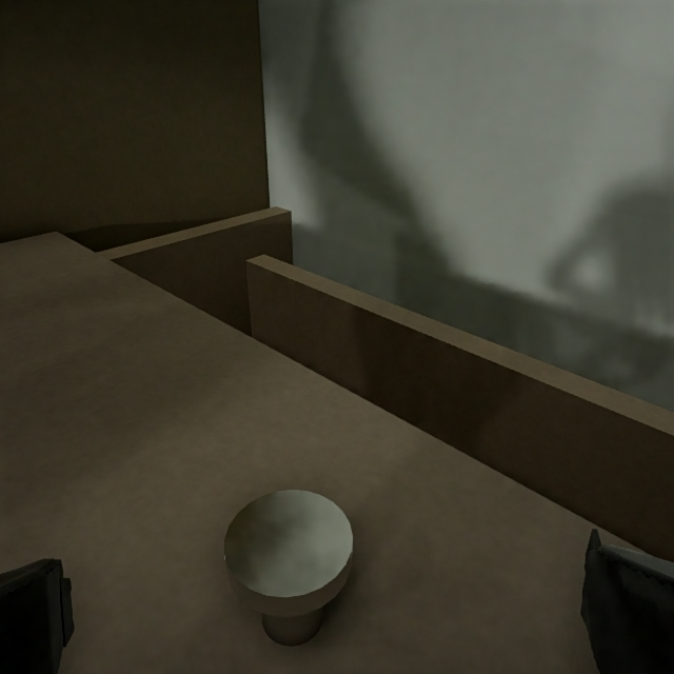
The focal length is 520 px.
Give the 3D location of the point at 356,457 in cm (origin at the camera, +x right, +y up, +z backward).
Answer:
(0.5, -3.2, -13.8)

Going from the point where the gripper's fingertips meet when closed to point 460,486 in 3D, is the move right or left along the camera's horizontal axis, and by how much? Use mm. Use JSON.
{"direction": "right", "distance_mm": 32}

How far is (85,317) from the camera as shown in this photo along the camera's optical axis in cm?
20.5

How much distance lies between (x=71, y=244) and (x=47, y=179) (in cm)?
4.6

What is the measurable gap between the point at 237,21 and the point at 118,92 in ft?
0.324

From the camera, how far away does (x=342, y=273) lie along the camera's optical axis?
0.391 m

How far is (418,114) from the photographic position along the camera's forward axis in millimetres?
300

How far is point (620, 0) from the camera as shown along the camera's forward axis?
0.217 meters

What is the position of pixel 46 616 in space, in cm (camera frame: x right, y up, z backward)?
(-3.8, -3.7, -6.8)

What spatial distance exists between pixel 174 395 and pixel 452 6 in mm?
241

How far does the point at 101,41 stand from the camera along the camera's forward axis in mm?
288

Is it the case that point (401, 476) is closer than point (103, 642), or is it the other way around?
point (103, 642)

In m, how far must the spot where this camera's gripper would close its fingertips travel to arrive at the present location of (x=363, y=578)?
0.034

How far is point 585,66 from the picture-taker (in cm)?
23.4

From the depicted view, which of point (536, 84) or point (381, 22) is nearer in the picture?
point (536, 84)

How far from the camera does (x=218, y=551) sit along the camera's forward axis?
11.2 centimetres

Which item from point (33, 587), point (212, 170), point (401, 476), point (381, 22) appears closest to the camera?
point (33, 587)

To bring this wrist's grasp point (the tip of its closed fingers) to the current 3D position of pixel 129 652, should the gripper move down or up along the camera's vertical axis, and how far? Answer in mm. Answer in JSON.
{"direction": "down", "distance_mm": 20}

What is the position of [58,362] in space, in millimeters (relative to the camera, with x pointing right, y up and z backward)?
(-95, -9, -176)

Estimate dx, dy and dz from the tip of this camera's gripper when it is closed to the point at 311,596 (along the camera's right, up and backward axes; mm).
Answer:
(-3, -3, -5)

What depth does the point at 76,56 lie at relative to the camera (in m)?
0.281

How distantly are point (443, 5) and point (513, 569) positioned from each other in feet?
0.894

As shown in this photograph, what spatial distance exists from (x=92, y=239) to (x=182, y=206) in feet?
0.218

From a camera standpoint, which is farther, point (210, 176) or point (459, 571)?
point (210, 176)

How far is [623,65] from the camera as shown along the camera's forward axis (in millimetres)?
224

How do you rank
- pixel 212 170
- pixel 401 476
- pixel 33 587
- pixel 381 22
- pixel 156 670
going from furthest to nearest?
pixel 212 170
pixel 381 22
pixel 401 476
pixel 156 670
pixel 33 587

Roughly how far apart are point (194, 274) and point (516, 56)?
0.235 metres
